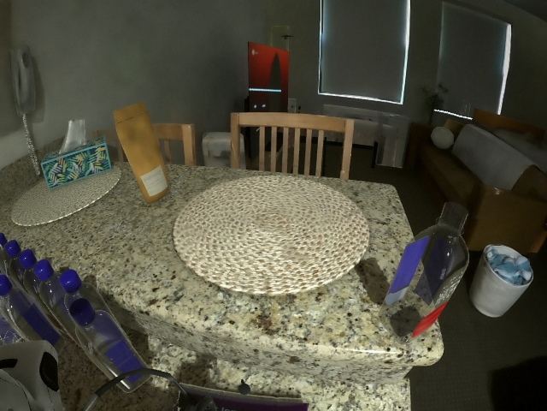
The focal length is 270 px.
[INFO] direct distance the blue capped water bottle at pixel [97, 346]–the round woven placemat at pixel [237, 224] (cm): 32
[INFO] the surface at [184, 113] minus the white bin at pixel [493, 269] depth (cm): 52
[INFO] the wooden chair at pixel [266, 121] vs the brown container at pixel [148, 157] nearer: brown container
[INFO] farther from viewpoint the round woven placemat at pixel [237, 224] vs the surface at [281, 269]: round woven placemat at pixel [237, 224]
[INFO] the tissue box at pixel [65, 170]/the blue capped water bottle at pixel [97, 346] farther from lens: tissue box
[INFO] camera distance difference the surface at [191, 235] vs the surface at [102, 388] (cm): 33
